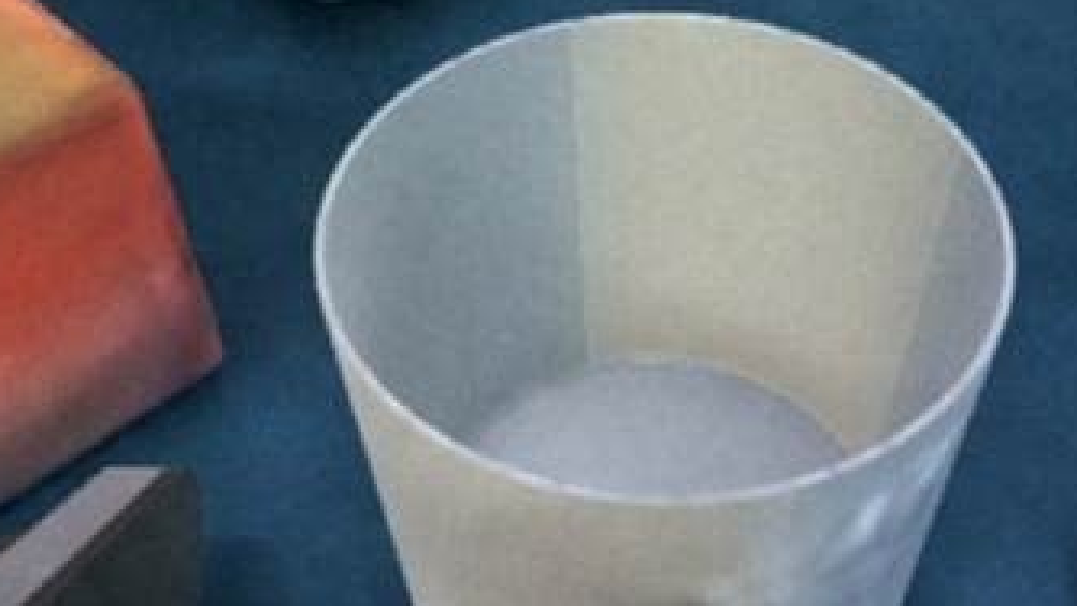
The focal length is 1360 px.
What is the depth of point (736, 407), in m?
0.148
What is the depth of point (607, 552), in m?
0.091
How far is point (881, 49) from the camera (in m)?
0.197
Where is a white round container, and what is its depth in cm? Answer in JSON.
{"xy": [536, 275], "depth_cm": 14.1}
